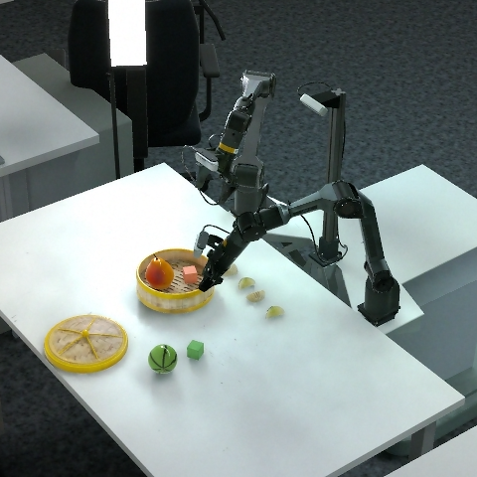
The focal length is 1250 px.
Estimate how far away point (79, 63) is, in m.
4.514
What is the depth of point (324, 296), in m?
3.528
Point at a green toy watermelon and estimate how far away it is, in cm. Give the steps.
Location: (160, 359)
Opposite edges: (152, 348), (173, 369)
Apparent size = √((173 − 152)² + (369 − 348)²) = 30 px
Real size ≈ 7.5 cm
Distance = focal length × real size ÷ apparent size = 1250 × 7.5 ÷ 30 = 312.5 cm
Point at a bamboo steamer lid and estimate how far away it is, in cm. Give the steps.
Location: (77, 346)
Opposite edges: (43, 344), (128, 344)
Apparent size = 128 − 43 = 85 px
Real size ≈ 22.2 cm
Distance = focal length × real size ÷ apparent size = 1250 × 22.2 ÷ 85 = 326.5 cm
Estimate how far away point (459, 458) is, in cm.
303.2
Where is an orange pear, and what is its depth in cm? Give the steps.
Location: (164, 272)
Opposite edges: (153, 287), (165, 261)
Apparent size = √((165 − 153)² + (287 − 261)²) = 29 px
Real size ≈ 8.0 cm
Distance = focal length × real size ÷ apparent size = 1250 × 8.0 ÷ 29 = 344.8 cm
